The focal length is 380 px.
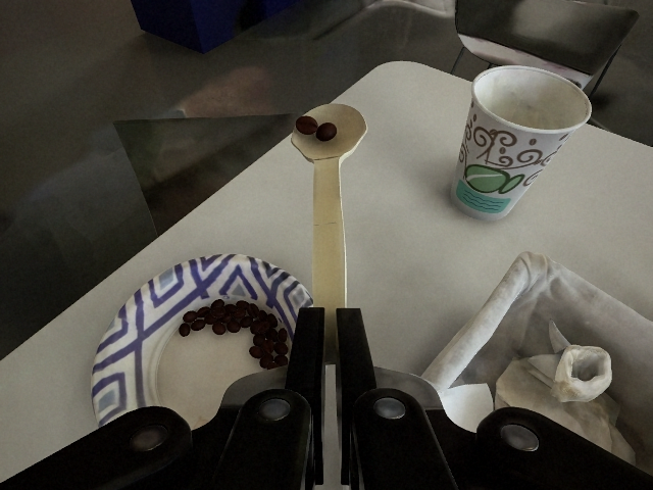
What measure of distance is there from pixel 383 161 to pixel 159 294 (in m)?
0.263

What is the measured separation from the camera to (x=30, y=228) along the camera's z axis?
4.217ft

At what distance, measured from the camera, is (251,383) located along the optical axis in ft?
0.254

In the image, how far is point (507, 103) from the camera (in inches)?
13.50

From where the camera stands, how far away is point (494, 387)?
268 millimetres

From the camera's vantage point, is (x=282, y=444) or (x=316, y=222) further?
(x=316, y=222)

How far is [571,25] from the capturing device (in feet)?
3.948

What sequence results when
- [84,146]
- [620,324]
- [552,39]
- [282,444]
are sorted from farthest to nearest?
[84,146]
[552,39]
[620,324]
[282,444]

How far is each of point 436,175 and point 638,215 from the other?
197mm

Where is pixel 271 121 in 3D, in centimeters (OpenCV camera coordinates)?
(-7.8, -17.5, 54.4)

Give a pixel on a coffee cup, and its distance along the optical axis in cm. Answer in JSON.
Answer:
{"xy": [518, 105], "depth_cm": 34.2}

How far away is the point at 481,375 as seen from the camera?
0.273 metres

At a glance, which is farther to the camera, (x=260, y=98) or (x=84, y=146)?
(x=260, y=98)

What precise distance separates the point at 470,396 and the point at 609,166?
35.3 centimetres

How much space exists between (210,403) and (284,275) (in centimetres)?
10.2

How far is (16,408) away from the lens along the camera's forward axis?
0.264 metres

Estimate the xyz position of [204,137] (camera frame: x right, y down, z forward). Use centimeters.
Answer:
(-17.3, -15.3, 54.4)

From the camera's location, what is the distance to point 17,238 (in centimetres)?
125.9
